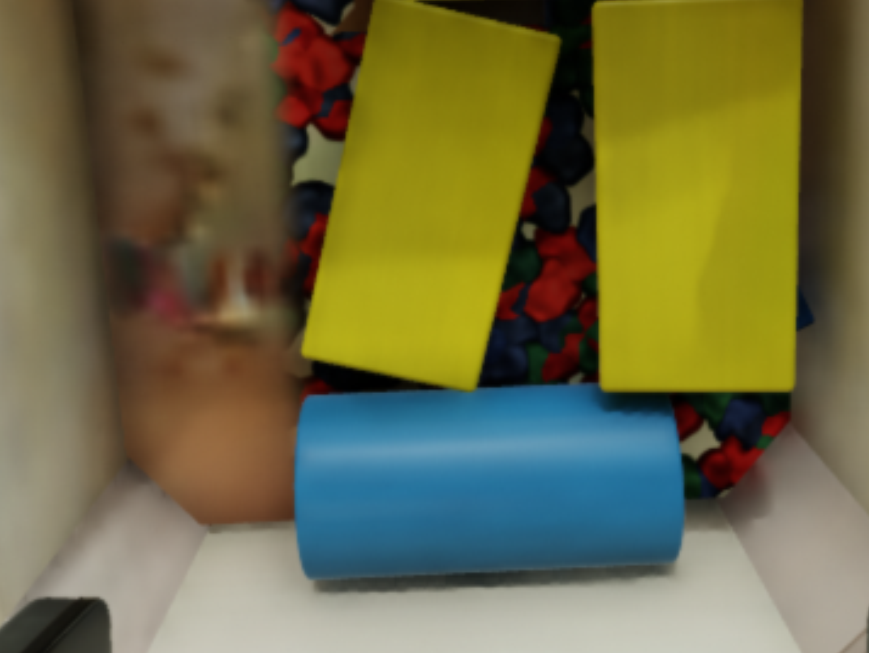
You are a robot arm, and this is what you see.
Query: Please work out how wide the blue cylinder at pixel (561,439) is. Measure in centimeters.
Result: Approx. 2.9 cm.
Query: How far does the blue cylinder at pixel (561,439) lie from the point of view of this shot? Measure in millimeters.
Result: Approx. 155 mm.
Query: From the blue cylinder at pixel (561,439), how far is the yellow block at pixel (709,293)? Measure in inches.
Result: Approx. 1.3 in.
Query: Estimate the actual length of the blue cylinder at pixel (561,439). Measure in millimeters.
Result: Approx. 60 mm.
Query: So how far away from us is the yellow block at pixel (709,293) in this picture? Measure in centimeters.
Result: Approx. 15.0 cm.
